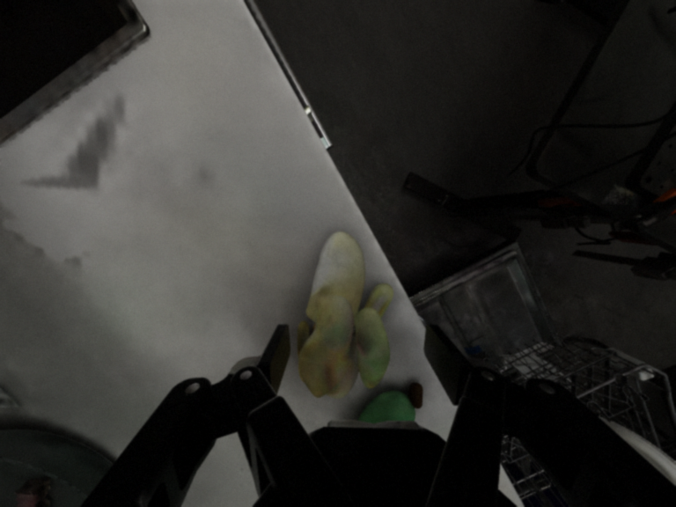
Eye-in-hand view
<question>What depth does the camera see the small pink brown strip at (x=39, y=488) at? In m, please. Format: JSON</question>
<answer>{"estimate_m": 0.231}</answer>
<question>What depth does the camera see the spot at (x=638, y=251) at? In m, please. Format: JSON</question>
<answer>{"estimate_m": 1.116}</answer>
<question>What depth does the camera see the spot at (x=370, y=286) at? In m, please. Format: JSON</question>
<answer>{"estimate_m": 0.207}</answer>
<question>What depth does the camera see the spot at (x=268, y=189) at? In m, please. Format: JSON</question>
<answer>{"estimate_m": 0.188}</answer>
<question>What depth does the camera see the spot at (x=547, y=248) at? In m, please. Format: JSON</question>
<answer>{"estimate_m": 1.106}</answer>
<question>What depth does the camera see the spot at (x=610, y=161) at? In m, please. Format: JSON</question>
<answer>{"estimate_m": 0.320}</answer>
